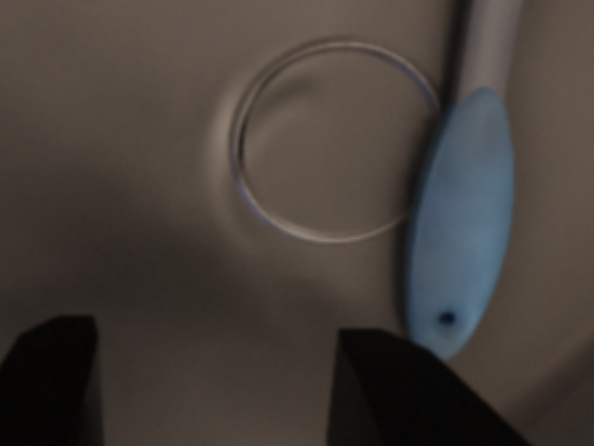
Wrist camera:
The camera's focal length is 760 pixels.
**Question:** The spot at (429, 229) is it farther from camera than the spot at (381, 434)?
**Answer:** Yes.

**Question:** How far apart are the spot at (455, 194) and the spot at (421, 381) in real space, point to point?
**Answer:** Straight line: 4.3 cm.

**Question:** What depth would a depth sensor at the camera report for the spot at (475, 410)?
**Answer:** Close to 10.0 cm.

